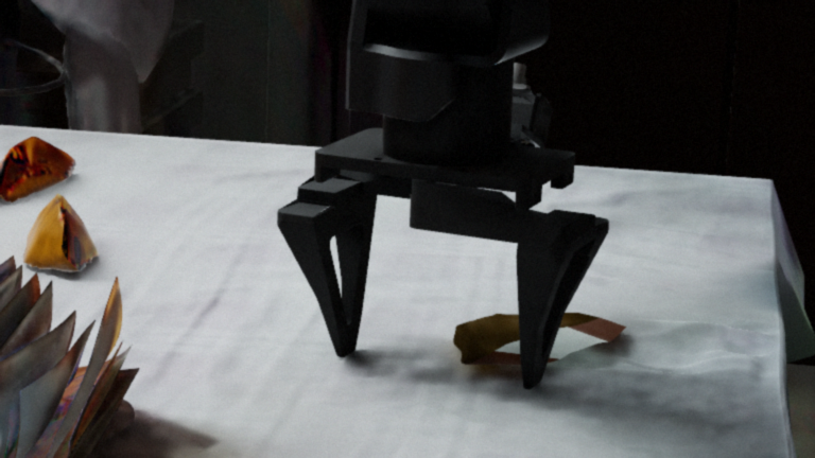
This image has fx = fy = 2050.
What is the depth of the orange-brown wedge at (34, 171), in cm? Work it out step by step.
True size ≈ 3.2 cm
Opposite edges: (21, 141), (42, 189)
Size in pixels = √((42 - 21)² + (189 - 141)²) = 52 px
Depth = focal length · true size / size in pixels = 2050 · 3.2 / 52 = 126.2 cm
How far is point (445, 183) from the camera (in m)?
0.876
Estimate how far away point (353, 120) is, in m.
2.728
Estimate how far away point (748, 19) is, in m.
2.620
